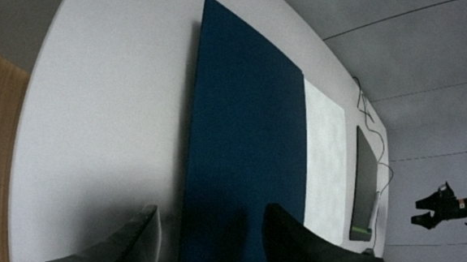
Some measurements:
### What side-to-side motion aligns the claw with the notebook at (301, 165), in millimeters?
85 millimeters to the right.

### How far does the TCP still need to travel forward to reach the level of the notebook, in millimeters?
Approx. 89 millimeters.

### Can you confirm the spot at (257, 188) lies to the right of the end effector? Answer yes or no.
Yes.

